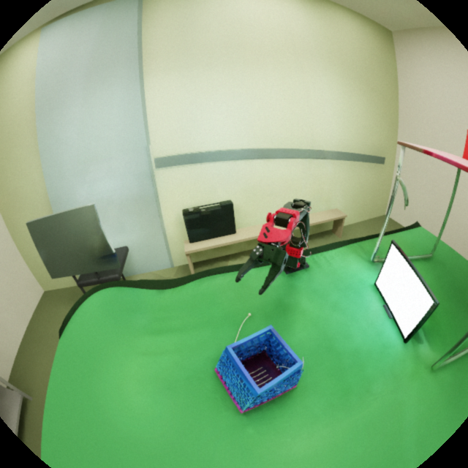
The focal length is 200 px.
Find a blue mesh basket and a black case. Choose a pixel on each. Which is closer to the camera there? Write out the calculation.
Blue mesh basket: pixel (284, 375), depth: about 25.6 cm
Black case: pixel (224, 222), depth: about 171.7 cm
Depths: 25.6 < 171.7
Answer: blue mesh basket
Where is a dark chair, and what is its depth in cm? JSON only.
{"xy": [56, 235], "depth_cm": 102.8}
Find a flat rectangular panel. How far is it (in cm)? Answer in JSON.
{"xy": [401, 287], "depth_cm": 42.0}
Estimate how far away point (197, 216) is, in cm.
162.4
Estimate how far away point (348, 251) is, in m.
0.74
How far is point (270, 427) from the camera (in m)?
0.28
